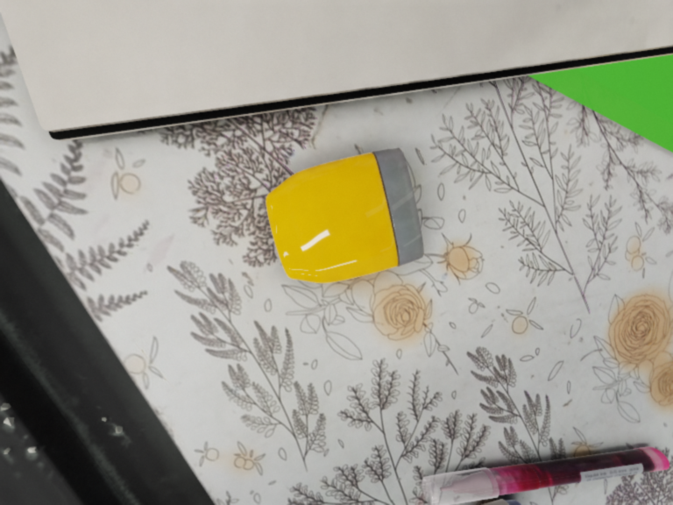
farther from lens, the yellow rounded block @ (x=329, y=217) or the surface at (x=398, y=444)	surface at (x=398, y=444)
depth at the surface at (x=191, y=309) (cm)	10.6
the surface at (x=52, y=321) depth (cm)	10.9
